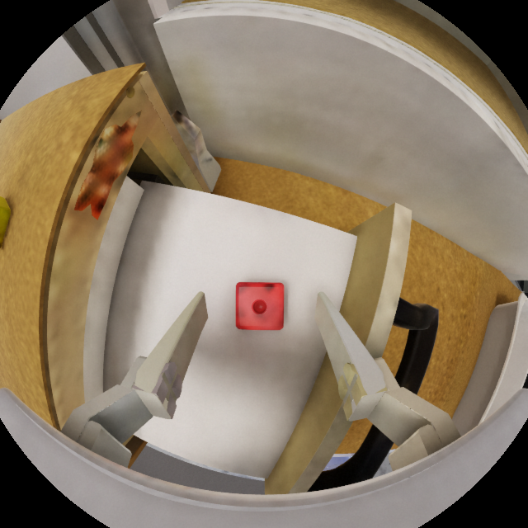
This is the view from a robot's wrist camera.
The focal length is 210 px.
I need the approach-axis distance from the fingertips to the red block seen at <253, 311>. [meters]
approx. 0.02 meters
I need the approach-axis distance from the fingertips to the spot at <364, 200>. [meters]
approx. 0.23 meters
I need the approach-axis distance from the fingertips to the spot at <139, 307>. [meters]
approx. 0.05 meters
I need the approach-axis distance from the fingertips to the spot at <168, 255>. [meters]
approx. 0.07 meters
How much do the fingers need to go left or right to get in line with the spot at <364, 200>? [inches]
7 inches right
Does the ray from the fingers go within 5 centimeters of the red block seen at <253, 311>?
yep
